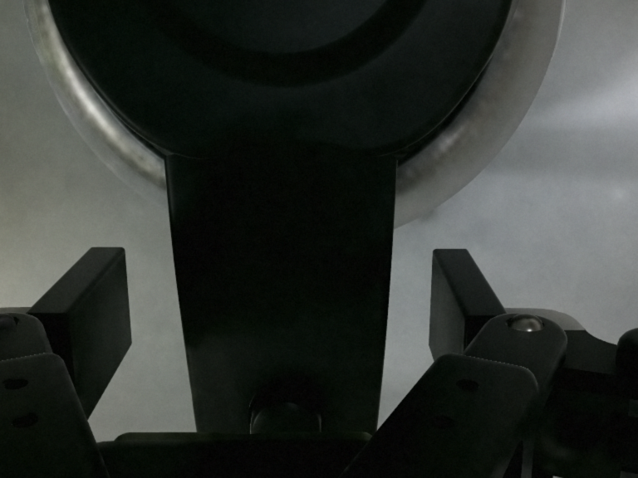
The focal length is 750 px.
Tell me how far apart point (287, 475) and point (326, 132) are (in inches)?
2.60

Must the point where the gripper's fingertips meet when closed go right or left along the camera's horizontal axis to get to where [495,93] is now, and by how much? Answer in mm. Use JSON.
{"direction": "right", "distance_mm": 41}

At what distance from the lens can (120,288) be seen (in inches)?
5.87

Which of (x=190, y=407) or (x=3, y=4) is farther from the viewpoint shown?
(x=190, y=407)

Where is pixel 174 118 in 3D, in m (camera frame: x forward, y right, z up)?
(0.127, -0.024, 0.020)

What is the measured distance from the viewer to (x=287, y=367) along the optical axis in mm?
140

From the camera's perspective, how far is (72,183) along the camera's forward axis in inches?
15.19

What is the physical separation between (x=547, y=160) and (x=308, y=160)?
0.239m

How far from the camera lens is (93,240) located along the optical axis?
391 millimetres

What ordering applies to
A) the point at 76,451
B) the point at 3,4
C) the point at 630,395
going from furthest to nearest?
the point at 3,4 → the point at 630,395 → the point at 76,451

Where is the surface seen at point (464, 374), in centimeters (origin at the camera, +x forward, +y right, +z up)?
(8.4, 1.6, -1.5)

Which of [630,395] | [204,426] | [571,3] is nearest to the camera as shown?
[630,395]

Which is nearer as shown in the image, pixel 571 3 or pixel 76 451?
pixel 76 451

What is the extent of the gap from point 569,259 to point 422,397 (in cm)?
29.0

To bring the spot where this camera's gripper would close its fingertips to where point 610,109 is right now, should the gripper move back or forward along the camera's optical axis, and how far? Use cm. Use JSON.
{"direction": "forward", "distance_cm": 17.1}

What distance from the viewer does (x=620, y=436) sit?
0.103 m

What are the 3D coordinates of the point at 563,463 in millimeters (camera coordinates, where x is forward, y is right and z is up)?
(107, 35, -32)

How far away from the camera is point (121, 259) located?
0.150m

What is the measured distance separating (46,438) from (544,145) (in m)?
0.304

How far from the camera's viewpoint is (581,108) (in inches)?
13.13

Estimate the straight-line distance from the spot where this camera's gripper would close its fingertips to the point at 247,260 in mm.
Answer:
29

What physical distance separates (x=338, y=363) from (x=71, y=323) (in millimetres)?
49

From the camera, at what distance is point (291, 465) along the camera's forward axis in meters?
0.078

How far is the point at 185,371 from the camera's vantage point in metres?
0.398

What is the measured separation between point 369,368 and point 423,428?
6.9 centimetres

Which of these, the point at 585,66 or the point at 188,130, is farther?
the point at 585,66

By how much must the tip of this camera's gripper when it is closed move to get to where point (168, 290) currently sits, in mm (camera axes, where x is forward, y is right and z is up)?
(229, -70, -15)
